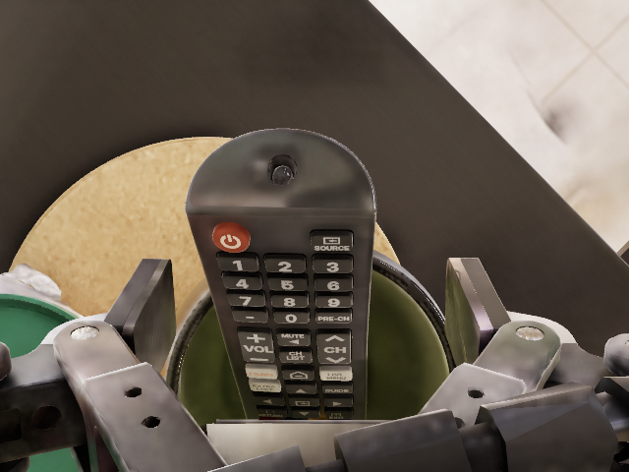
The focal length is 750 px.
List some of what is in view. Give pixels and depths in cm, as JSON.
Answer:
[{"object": "black remote", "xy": [312, 262], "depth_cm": 18.5}]

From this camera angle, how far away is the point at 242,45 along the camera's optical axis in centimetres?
35.5

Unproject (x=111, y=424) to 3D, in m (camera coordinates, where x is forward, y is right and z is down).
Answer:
(0.109, -0.029, 0.027)

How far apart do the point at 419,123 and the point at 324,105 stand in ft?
0.150

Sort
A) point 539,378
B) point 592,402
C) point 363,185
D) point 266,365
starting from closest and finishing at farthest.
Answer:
point 592,402
point 539,378
point 363,185
point 266,365

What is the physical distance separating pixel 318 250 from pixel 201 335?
5.39 inches

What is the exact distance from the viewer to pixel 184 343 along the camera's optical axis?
21.9 cm

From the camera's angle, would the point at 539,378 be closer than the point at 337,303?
Yes

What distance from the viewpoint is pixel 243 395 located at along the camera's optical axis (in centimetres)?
25.5

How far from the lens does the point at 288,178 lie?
0.172 meters

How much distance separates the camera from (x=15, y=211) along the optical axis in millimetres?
336

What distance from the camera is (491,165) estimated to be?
0.357 meters

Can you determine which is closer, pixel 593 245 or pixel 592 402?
pixel 592 402

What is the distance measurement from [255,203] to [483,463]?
10.1 centimetres

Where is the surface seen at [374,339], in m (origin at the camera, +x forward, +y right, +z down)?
(0.320, 0.026, 0.044)

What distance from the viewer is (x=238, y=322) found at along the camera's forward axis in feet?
0.696

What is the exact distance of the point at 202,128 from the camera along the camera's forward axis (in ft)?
1.142

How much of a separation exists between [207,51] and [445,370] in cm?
19.1
